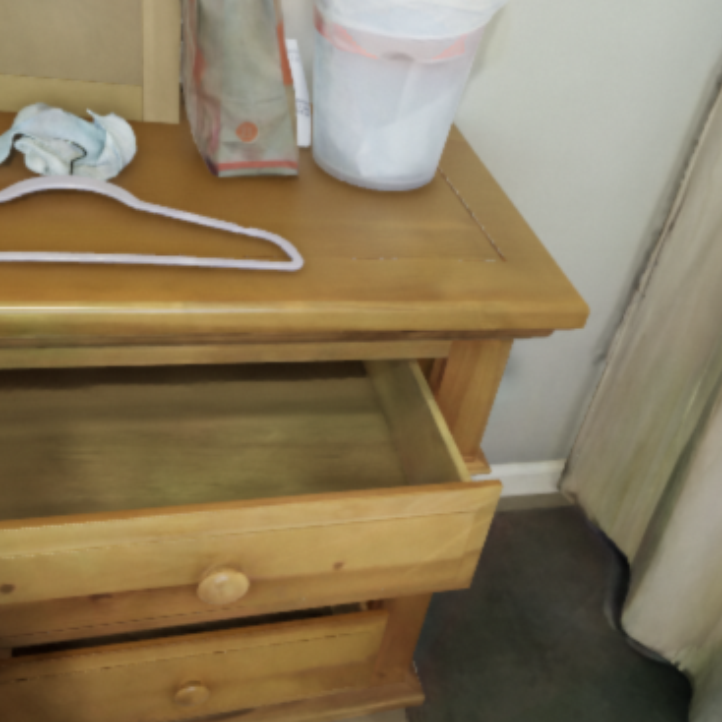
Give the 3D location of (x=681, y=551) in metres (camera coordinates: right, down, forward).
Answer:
(0.551, 0.328, 1.421)

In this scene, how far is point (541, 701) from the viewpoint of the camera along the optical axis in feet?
4.893

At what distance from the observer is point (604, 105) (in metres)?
1.344

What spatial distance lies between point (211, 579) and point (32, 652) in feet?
2.115

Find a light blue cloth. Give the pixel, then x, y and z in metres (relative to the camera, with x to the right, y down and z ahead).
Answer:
[36,128], at (-0.349, -0.251, 0.975)

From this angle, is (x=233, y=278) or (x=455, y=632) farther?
(x=455, y=632)

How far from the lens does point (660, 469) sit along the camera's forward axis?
1.577 metres

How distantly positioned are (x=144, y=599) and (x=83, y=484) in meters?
0.198

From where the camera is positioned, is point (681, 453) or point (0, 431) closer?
point (0, 431)

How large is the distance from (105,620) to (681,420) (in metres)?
1.093

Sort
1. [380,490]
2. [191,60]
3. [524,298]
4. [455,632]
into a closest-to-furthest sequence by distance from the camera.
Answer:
[380,490], [524,298], [191,60], [455,632]

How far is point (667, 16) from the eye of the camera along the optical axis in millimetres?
1273

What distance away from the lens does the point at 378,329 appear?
858mm

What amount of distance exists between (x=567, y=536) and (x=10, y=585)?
1.326m

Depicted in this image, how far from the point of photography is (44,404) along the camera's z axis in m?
1.031

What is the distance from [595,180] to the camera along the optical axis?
1429 mm

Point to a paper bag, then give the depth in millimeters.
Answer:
[227, 42], 922 millimeters

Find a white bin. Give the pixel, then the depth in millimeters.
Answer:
[404,44], 915 millimeters

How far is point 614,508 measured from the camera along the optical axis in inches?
67.90

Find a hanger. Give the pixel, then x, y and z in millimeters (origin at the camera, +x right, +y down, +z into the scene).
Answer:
[16, 189], at (-334, -167, 877)

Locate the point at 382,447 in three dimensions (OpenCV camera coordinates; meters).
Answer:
(0.028, 0.106, 1.049)
